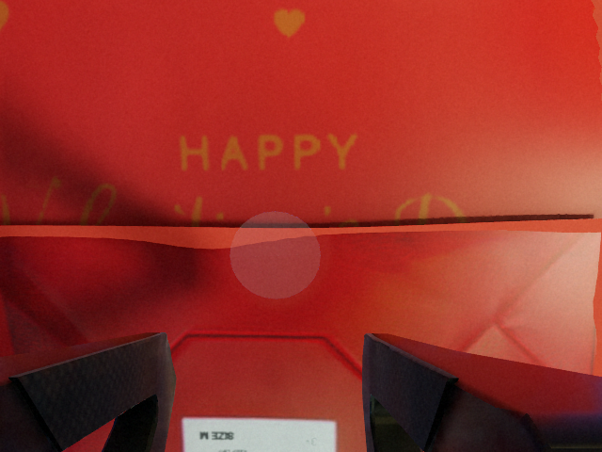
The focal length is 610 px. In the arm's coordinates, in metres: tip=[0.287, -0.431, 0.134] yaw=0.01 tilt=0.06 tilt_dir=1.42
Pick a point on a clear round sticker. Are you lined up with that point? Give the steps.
Clear round sticker: at (259, 256)
Where the gripper would land: (275, 293)
Error right in the image ≈ -0.004 m
Error up in the image ≈ 0.010 m
Image right, in the arm's axes = (cos(yaw), sin(yaw)) = (cos(0.01), sin(0.01)) = (1.000, 0.010)
Image up, in the arm's axes = (-sin(yaw), cos(yaw)) = (-0.010, 1.000)
Move = error right · image right + error up · image up = -0.004 · (1.000, 0.010) + 0.010 · (-0.010, 1.000) = (-0.004, 0.010) m
Target = tip + move = (0.287, -0.431) + (-0.004, 0.010) = (0.283, -0.421) m
Distance to move = √((-0.004)² + 0.010²) = 0.011 m
Lined up (within 0.02 m)? 0.011 < 0.02, so yes
